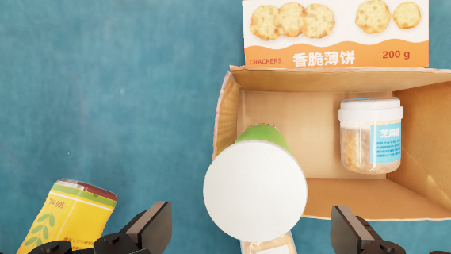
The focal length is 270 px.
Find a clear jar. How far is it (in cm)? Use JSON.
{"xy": [356, 156], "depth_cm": 32.8}
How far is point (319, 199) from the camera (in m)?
0.308
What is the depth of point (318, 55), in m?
0.334
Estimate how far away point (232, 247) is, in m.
0.419
